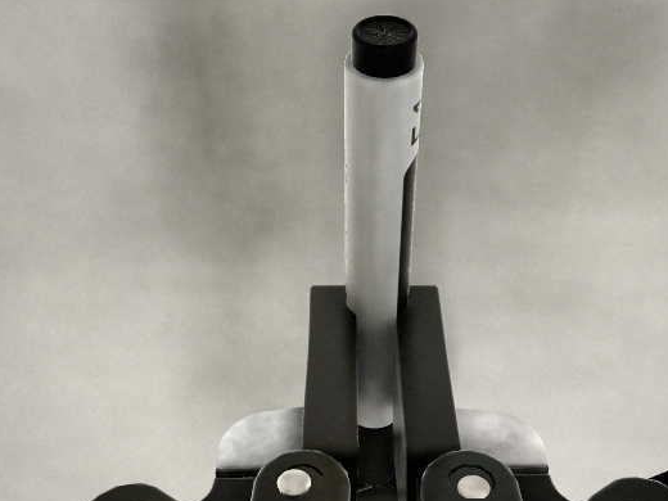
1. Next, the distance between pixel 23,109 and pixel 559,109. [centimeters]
9.3 centimeters.
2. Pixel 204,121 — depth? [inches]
6.3 inches.
